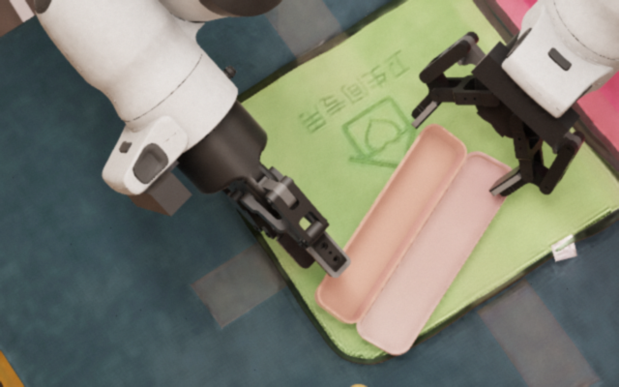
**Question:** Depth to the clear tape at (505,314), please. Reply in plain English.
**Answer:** The clear tape at (505,314) sits about 197 cm away.

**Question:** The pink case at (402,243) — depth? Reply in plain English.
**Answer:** Maybe 201 cm.

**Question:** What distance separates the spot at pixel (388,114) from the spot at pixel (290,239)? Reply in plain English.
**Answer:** Estimated: 17 cm.

